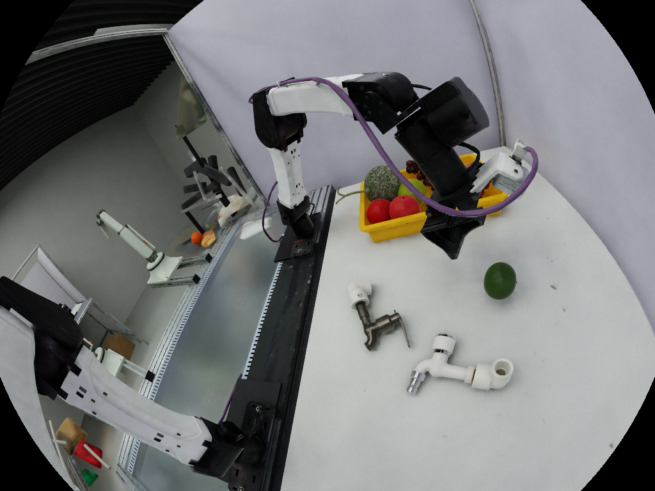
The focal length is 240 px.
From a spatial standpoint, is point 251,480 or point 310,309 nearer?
point 251,480

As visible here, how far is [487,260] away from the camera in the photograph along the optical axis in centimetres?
42.2

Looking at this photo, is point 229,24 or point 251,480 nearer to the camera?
point 251,480

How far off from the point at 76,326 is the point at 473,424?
524 millimetres

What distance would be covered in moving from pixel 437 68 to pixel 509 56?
0.831 ft

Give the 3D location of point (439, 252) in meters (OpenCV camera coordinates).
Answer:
(0.246, 0.016, 0.494)

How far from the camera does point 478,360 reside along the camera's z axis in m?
0.302

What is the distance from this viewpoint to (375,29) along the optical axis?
1.794 ft

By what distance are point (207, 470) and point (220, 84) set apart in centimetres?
106.9

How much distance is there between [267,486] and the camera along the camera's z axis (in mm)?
259

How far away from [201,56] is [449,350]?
1.131 meters

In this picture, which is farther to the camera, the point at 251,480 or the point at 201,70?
the point at 201,70

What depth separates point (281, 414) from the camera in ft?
1.203

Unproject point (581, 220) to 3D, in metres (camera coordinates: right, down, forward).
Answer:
(0.601, -0.060, 0.346)

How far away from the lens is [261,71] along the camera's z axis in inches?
26.79

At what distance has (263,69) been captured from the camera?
0.675 meters

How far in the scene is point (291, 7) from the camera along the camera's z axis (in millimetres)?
515
